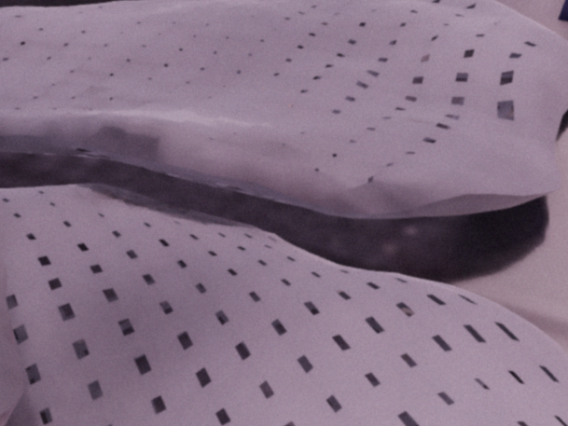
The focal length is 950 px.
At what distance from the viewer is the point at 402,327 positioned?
20.7 cm

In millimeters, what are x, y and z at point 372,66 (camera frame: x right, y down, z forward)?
(29, -49, 326)

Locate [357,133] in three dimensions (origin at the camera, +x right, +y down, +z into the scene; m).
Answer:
(0.021, -0.023, 0.274)

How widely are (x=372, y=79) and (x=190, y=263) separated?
12.0 centimetres

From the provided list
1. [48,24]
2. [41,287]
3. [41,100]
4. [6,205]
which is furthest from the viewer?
[48,24]

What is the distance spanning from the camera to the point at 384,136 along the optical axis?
0.276 meters

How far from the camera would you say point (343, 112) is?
290mm

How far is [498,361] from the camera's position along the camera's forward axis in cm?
20.7

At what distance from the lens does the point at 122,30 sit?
323mm

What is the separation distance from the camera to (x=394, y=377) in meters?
0.193

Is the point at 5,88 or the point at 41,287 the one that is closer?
the point at 41,287

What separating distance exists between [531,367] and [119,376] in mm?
89

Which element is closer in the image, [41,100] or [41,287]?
[41,287]

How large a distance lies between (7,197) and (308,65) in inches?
4.60

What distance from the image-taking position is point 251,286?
0.216 metres

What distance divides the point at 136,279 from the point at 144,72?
0.103m

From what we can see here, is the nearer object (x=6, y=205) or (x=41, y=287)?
(x=41, y=287)

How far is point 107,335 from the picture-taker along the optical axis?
20.0cm

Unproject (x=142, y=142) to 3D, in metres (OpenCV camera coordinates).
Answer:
(-0.037, -0.019, 0.246)

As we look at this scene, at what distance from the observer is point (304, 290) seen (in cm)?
21.6

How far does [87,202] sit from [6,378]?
3.83 inches

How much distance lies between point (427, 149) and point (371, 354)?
9.2 cm

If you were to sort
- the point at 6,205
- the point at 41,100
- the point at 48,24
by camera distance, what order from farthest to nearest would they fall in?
the point at 48,24
the point at 41,100
the point at 6,205
